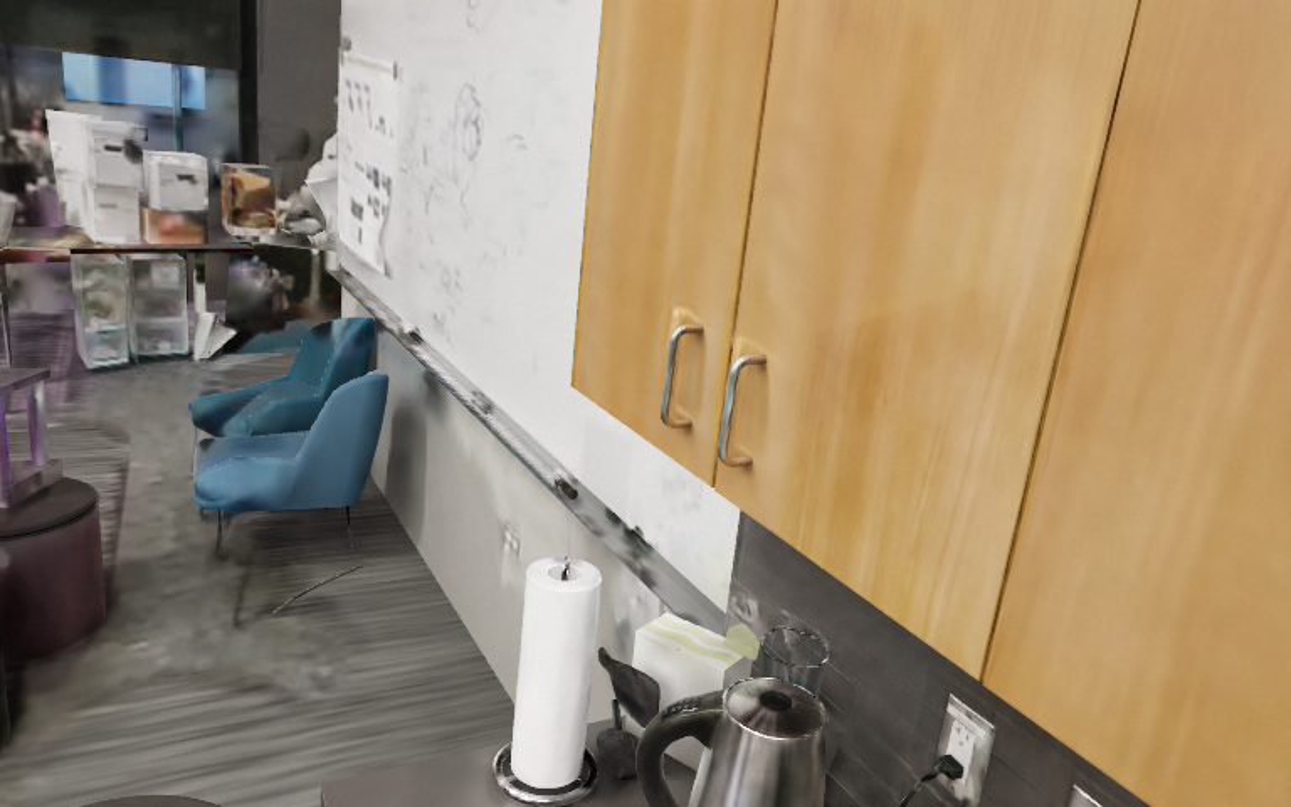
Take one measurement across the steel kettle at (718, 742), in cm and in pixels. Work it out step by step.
Physical size ≈ 22.5 cm
Edge pixels: (638, 742), (840, 742)
Size in pixels = 840 - 638 = 202 px
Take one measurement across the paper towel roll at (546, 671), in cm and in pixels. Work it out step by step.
Physical size ≈ 9.3 cm
Edge pixels: (517, 669), (591, 676)
Size in pixels = sqrt((591 - 517)^2 + (676 - 669)^2) = 74 px
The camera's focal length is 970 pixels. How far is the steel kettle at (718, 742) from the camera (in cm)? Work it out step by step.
Depth = focal length * physical size / size in pixels = 970 * 22.5 / 202 = 108.0 cm
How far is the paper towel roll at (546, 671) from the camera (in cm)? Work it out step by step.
Depth = focal length * physical size / size in pixels = 970 * 9.3 / 74 = 121.9 cm
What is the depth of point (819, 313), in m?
0.784
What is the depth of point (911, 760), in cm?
113.9
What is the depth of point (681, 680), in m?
1.310
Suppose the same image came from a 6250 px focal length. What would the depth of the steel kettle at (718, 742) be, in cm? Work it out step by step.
Depth = focal length * physical size / size in pixels = 6250 * 22.5 / 202 = 696.2 cm
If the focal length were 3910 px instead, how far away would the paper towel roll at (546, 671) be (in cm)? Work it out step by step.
Depth = focal length * physical size / size in pixels = 3910 * 9.3 / 74 = 491.4 cm
